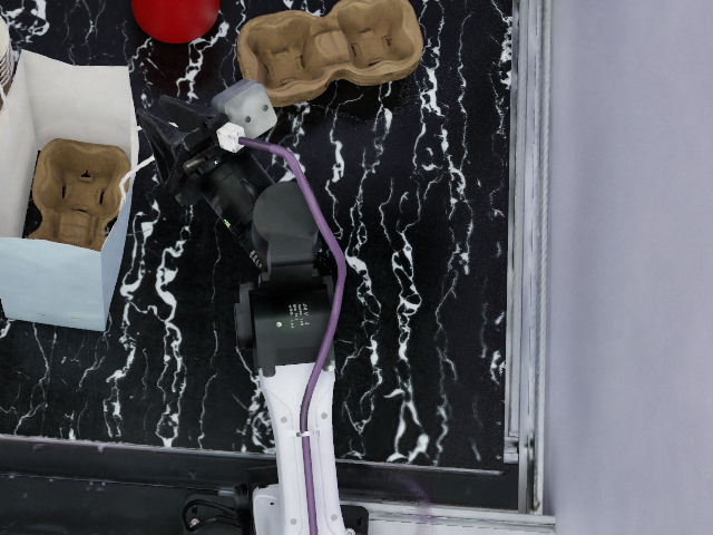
| sensor-to-spot at 68,220 distance | 6.2 ft |
| sensor-to-pulp carrier at 320,42 distance | 6.5 ft |
| sensor-to-light blue paper bag at 62,88 distance | 5.8 ft |
| sensor-to-spot at 198,258 distance | 6.4 ft |
| sensor-to-spot at 605,416 distance | 5.5 ft |
| sensor-to-spot at 650,175 distance | 5.2 ft |
